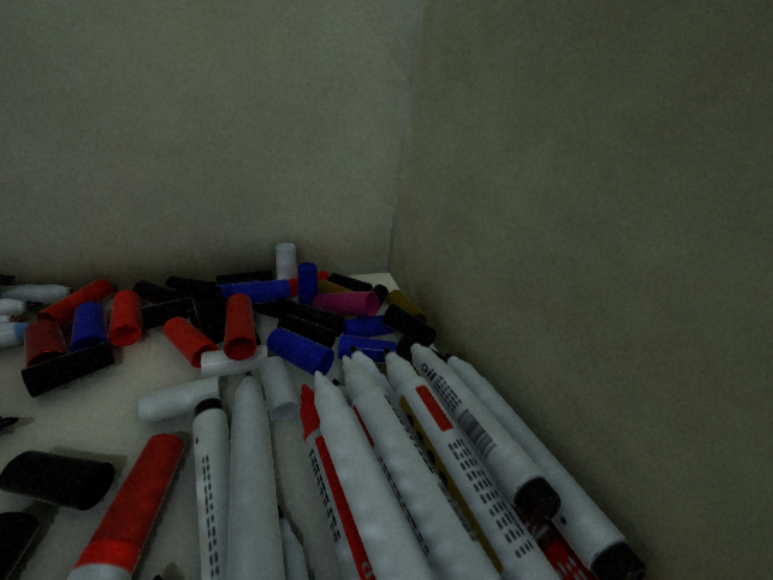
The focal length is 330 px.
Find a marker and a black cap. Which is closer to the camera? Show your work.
Marker: at (388, 539), depth: about 10.7 cm
Black cap: at (47, 474), depth: about 12.9 cm
Compare the depths: 10.7 < 12.9
Closer: marker
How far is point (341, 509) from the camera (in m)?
0.13
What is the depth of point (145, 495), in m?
0.13
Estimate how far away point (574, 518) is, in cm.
11.0
